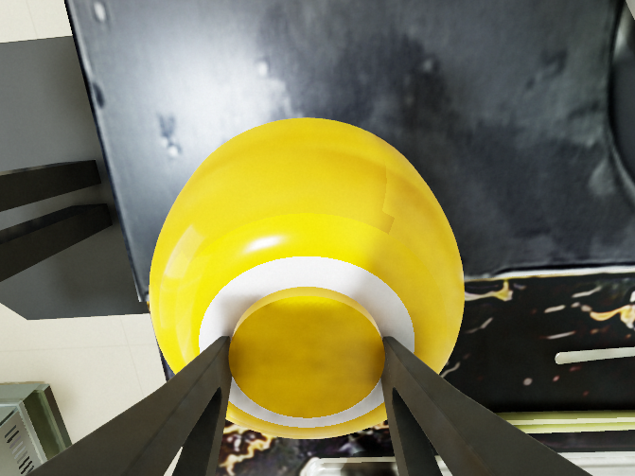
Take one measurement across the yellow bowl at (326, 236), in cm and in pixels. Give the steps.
True size ≈ 9.3 cm
Edge pixels: (201, 163), (382, 371)
Size in the image = √((382 − 201)² + (371 − 163)²) = 276 px
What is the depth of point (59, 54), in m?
0.628
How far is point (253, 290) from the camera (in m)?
0.097
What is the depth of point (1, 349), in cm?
115.2
